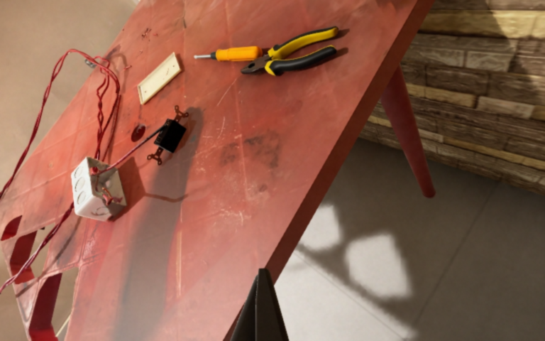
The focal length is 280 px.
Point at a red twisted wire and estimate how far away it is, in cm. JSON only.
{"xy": [92, 65], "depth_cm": 83.8}
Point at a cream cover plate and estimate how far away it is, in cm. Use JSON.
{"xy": [148, 84], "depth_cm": 61.5}
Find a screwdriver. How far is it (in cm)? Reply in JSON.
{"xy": [220, 54], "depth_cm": 49.6}
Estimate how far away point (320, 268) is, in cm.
102.4
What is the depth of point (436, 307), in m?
0.819
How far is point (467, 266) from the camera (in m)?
0.821
